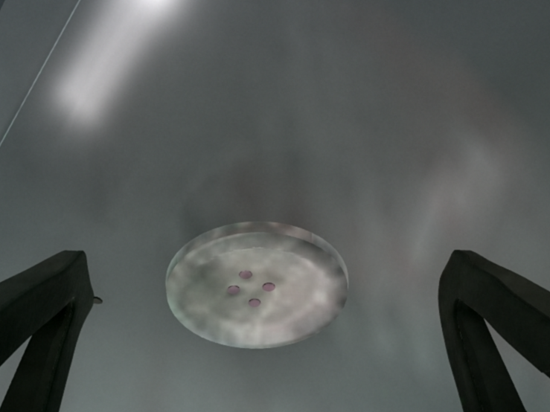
### What's the camera depth reading for the surface at [25, 274]? Report lengths in cm.
11.9

### Please compare the surface at [33, 298] and the surface at [262, 317] and say which is nearer to the camera.
surface at [33, 298]

### is the camera less than 9 cm away from the translucent disc at [260, 265]
(Y/N)
N

### Which is farther out, the surface at [507, 395] or the surface at [181, 294]?
surface at [181, 294]

